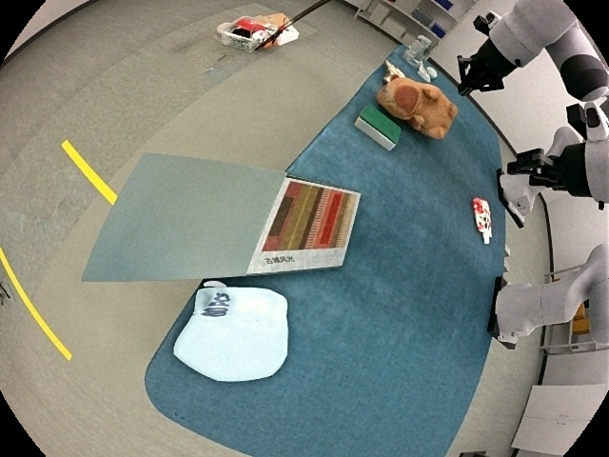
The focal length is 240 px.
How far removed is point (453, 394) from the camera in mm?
381

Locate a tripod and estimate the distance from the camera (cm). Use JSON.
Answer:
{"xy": [272, 36], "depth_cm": 134.2}

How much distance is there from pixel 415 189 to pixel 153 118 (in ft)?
4.570

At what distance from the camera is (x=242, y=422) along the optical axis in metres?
0.255

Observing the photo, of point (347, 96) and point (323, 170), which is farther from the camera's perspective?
point (347, 96)

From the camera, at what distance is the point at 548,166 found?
19.8 cm

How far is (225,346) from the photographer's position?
0.261 metres

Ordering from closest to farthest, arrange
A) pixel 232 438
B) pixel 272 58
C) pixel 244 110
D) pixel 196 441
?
pixel 232 438, pixel 196 441, pixel 244 110, pixel 272 58

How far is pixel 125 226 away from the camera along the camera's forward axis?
0.868 feet

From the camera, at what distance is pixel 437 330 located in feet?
1.348

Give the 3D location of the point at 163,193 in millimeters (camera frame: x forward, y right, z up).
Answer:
(297, -202, 50)

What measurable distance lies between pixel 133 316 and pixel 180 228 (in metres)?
0.865

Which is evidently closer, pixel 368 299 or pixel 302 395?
pixel 302 395

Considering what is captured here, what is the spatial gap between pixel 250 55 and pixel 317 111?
75.2 centimetres

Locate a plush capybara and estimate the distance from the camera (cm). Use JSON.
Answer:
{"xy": [428, 119], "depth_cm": 49.9}

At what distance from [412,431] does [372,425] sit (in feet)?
0.398

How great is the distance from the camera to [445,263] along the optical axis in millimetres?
471

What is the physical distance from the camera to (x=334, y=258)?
356 mm

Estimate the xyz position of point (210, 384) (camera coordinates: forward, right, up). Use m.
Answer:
(0.262, -0.129, -0.215)
